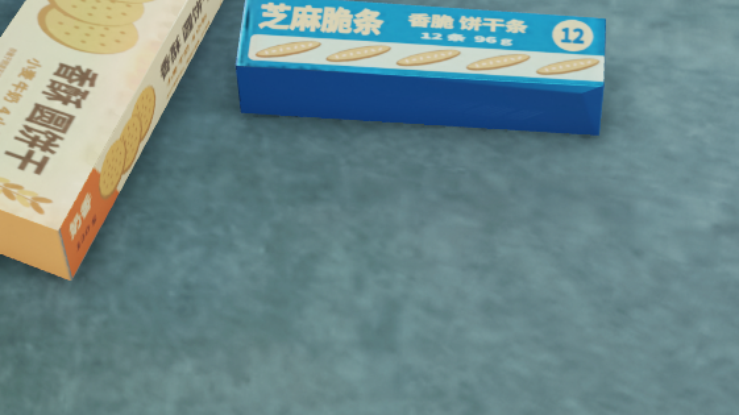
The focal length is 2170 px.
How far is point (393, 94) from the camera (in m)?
1.23
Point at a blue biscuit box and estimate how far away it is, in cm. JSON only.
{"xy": [474, 57], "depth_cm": 122.2}
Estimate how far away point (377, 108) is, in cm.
124.3
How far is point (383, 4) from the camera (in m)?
1.25
